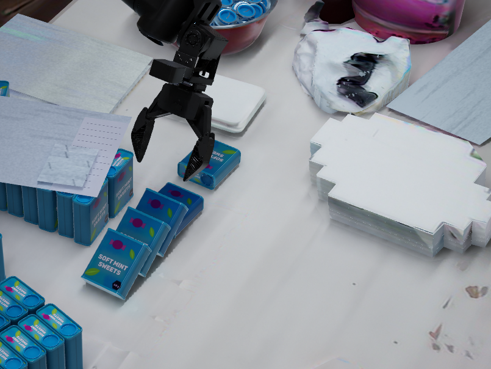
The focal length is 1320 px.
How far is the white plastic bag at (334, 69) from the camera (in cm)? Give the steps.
Physical size ≈ 25.4 cm
Edge pixels: (292, 66), (409, 76)
Apparent size = sqrt((409 - 292)^2 + (76 - 66)^2) = 117 px
Depth = focal length * physical size / apparent size = 1320 * 25.4 / 117 = 286.6 cm
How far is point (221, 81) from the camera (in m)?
2.768
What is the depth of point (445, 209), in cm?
243.5
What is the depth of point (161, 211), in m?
2.385
